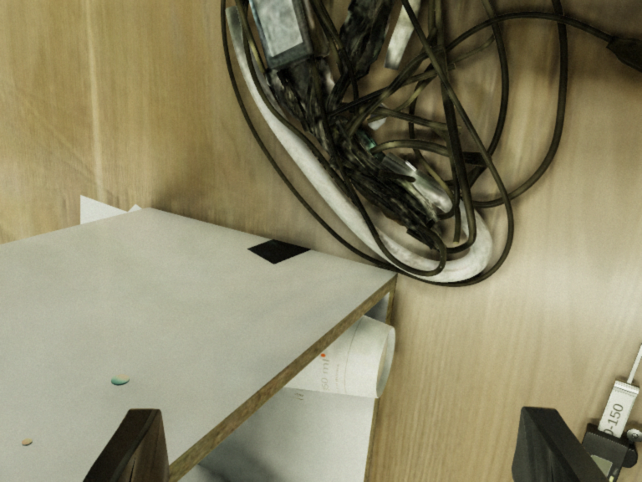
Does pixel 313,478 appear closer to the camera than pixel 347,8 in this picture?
No.

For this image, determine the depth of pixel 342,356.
About 16.0 inches.

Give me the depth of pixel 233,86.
About 18.8 inches.

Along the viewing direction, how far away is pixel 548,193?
About 15.0 inches.

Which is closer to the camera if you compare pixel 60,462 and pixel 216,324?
Pixel 60,462.

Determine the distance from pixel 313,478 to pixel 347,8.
About 17.8 inches.

